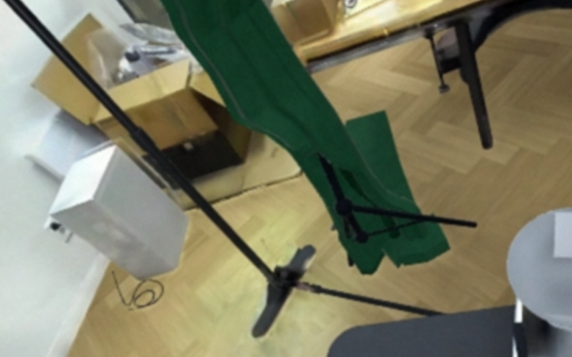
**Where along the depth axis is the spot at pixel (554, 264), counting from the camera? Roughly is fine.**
around 29 cm

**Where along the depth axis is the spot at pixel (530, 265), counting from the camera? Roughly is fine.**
around 30 cm

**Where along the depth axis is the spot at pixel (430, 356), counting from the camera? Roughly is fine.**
around 54 cm

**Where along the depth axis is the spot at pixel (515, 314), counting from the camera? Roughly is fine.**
around 50 cm

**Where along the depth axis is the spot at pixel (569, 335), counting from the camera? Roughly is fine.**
around 30 cm

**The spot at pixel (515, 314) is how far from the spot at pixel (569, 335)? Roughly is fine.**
around 22 cm

